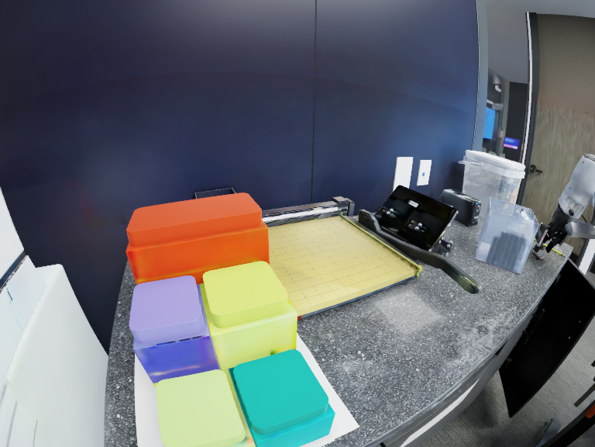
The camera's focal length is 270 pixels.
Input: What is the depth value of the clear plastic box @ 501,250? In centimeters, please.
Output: 57 centimeters
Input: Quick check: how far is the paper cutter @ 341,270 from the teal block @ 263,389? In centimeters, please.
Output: 31 centimeters
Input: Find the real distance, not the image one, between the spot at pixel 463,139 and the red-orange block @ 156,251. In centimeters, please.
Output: 126 centimeters
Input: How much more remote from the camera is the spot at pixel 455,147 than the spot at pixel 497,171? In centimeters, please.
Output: 22 centimeters
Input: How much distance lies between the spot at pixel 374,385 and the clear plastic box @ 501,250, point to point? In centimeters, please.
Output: 52 centimeters
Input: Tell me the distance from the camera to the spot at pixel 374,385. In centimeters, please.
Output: 32 centimeters
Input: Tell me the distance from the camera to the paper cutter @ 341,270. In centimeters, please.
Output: 51 centimeters
